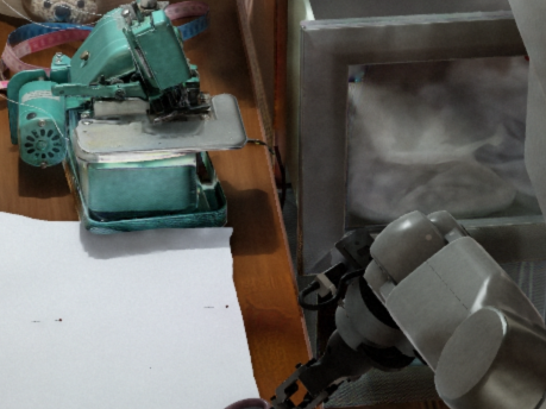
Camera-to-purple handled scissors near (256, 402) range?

Approximately 2.9 m

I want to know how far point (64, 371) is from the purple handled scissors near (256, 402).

Approximately 0.2 m

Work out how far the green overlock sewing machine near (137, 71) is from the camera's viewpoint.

Approximately 3.1 m

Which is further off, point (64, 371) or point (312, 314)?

Point (312, 314)

